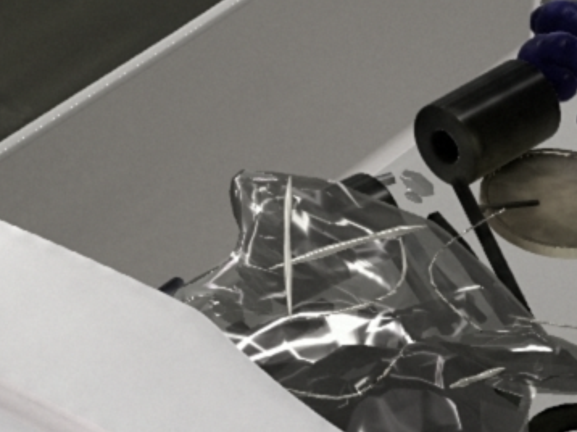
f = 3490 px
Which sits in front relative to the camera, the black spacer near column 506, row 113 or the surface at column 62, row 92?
black spacer near column 506, row 113
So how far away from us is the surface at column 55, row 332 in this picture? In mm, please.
357
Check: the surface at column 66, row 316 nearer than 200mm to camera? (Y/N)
N
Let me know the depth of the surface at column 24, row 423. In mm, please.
351
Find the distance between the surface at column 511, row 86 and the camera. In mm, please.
468
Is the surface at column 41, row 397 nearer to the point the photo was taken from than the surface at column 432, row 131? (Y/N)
Y
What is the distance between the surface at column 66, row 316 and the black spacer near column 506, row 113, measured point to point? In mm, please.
121
